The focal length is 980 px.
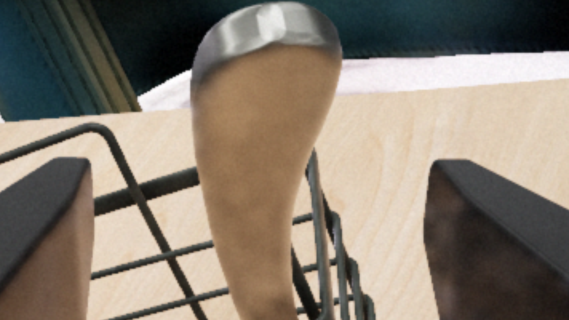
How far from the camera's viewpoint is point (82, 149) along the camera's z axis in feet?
2.037

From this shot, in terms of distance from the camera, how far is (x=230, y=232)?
149 millimetres

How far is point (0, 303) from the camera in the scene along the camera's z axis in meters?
0.073

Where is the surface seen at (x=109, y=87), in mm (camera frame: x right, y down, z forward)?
(-299, -124, 1661)

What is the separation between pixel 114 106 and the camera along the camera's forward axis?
168.2cm

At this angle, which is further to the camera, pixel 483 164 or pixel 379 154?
pixel 379 154

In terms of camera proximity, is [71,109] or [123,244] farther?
[71,109]

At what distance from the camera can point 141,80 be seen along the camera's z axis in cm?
177.1

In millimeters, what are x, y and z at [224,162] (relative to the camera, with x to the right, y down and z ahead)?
(-8, 0, 127)

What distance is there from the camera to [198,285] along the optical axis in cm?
45.3

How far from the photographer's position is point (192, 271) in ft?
1.523

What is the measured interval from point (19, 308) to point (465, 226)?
0.044 meters

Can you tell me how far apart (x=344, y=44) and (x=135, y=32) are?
0.390 meters

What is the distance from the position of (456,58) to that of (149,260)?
1.657m

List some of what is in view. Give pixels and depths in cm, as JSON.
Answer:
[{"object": "utensil", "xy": [283, 103], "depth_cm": 11.5}]

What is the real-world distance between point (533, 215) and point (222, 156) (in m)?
0.045

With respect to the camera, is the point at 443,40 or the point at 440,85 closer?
the point at 443,40

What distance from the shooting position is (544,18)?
4.568 feet
